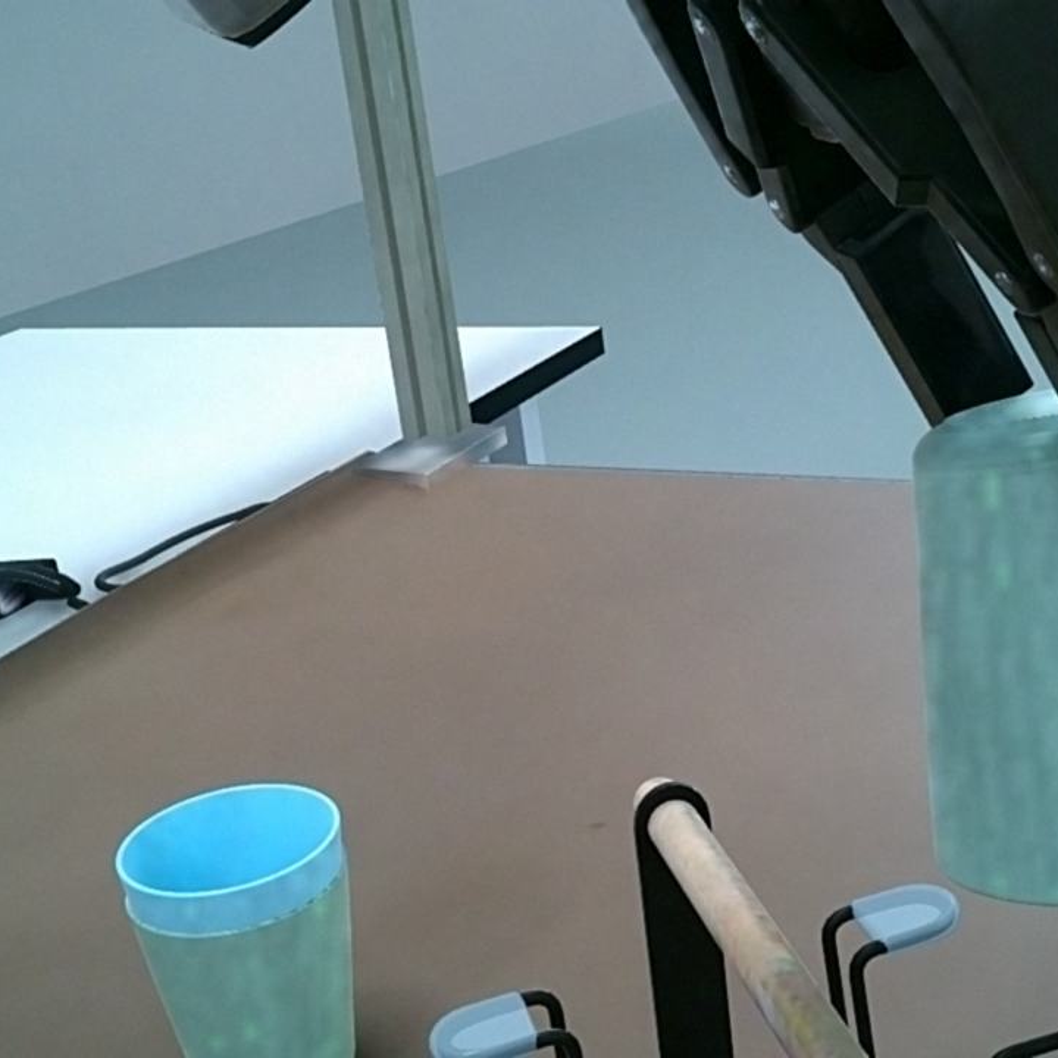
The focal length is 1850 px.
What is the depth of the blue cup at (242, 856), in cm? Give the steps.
Real size ~ 7.4 cm
Edge pixels: (123, 886), (340, 832)
Size in the image = sqrt((340 - 123)**2 + (886 - 832)**2) = 224 px
Distance from the camera = focal length * real size / size in the image = 1850 * 7.4 / 224 = 61.1 cm
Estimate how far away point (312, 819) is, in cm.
66.7
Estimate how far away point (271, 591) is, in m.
1.159
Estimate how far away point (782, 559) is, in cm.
110.9
